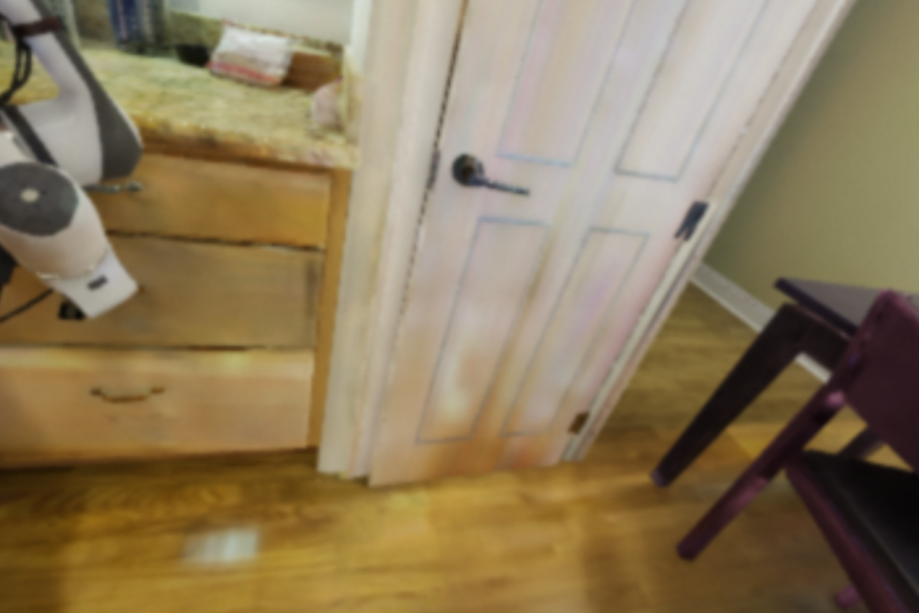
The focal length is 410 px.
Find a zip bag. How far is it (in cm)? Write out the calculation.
Pixel: (263, 58)
Edge pixels: (215, 47), (290, 64)
Span in pixels = sqrt((290 - 215)**2 + (64 - 47)**2) = 77 px
Actual span ~ 16.6 cm
Depth = focal length * actual span / span in pixels = 410 * 16.6 / 77 = 88.4 cm
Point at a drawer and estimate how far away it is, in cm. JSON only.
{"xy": [1, 381], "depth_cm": 77.3}
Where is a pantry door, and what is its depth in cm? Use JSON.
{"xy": [569, 79], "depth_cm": 67.2}
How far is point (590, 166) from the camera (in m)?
0.767
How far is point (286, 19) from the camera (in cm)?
110.0
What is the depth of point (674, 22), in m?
0.664
